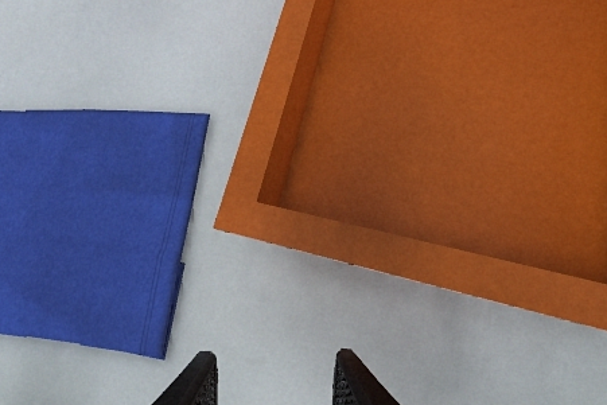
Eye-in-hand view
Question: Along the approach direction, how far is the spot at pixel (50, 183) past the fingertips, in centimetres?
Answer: 21.6 centimetres.

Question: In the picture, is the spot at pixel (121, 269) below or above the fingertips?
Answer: Above.

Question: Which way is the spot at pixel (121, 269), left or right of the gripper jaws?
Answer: Left.

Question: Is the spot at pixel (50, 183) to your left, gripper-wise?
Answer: Yes.

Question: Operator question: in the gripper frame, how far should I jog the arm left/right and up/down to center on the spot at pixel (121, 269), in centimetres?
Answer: Left: 13.2 centimetres, down: 3.4 centimetres.

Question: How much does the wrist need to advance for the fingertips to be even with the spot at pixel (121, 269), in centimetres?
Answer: 16.6 centimetres.

